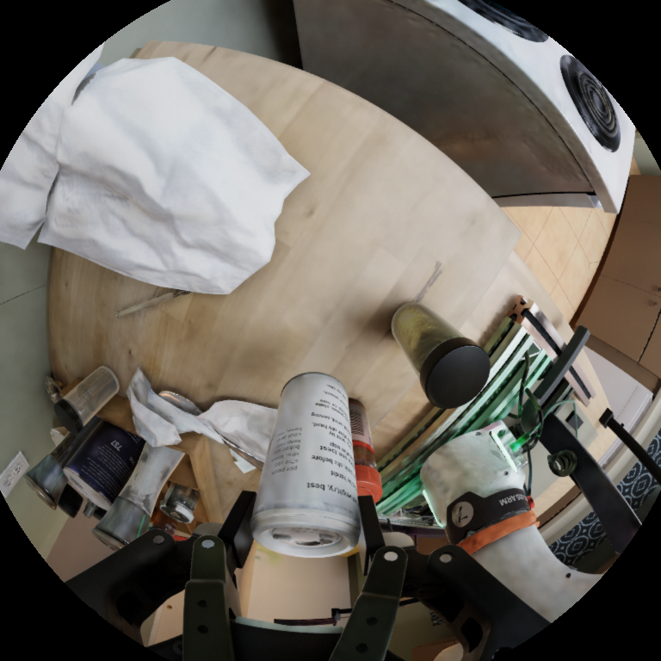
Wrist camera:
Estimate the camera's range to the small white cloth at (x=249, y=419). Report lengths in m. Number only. 0.292
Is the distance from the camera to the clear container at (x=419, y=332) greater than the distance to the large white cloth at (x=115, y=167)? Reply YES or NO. YES
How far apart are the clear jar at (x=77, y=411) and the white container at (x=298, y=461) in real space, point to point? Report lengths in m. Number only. 0.305
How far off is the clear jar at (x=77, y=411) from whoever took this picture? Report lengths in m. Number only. 0.183
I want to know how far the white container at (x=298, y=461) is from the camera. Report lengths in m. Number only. 0.103
